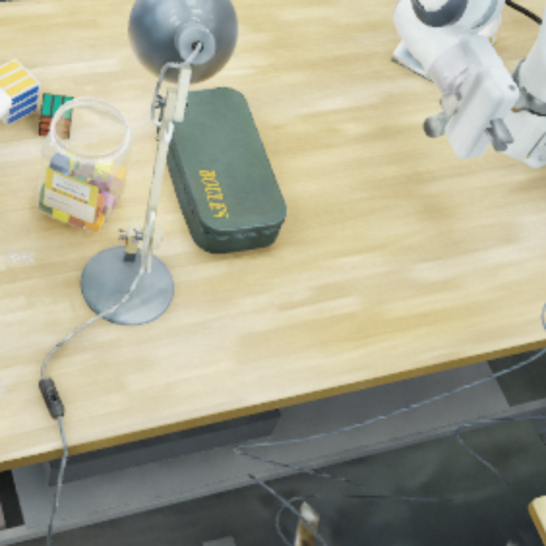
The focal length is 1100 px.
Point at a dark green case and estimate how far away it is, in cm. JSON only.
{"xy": [223, 134], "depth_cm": 189.8}
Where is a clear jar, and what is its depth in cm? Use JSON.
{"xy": [93, 161], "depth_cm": 168.0}
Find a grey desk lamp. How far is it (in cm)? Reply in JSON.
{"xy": [196, 26], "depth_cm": 141.4}
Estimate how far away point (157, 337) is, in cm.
173.0
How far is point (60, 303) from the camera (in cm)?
173.4
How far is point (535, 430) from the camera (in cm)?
263.1
